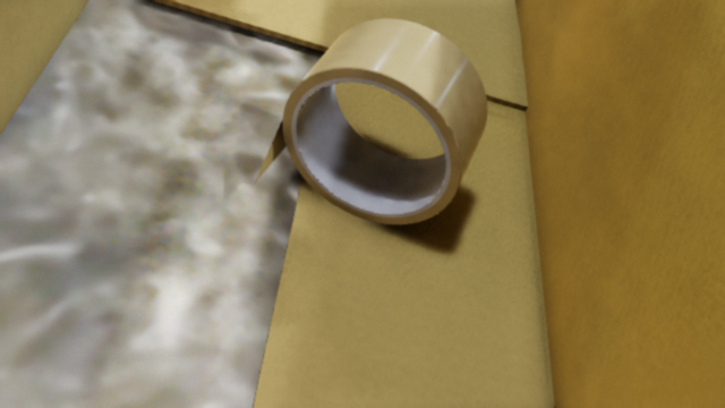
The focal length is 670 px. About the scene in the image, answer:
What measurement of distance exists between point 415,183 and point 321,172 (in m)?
0.050

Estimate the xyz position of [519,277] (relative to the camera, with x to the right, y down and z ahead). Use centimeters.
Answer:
(8.4, 3.9, 35.7)

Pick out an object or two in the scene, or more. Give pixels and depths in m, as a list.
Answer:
- tan packing tape roll (352, 186): 0.353 m

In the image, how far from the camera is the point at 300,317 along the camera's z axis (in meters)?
0.303

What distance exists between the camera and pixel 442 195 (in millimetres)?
317

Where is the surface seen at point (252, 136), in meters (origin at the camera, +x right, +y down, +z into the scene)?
(-0.061, -0.037, 0.369)

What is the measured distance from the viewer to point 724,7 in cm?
26.9

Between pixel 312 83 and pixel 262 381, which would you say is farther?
pixel 312 83

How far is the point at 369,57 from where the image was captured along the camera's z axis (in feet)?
0.962

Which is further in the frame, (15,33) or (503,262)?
(503,262)

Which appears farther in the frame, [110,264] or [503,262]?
[503,262]

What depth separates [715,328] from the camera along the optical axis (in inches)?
8.92

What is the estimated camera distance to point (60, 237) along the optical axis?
0.297m

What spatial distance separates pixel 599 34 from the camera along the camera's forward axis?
372 millimetres

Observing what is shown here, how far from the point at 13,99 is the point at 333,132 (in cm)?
15.8

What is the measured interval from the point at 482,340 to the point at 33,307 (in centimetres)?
20.1

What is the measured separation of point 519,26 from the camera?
20.08 inches

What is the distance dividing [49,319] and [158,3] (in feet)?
0.729
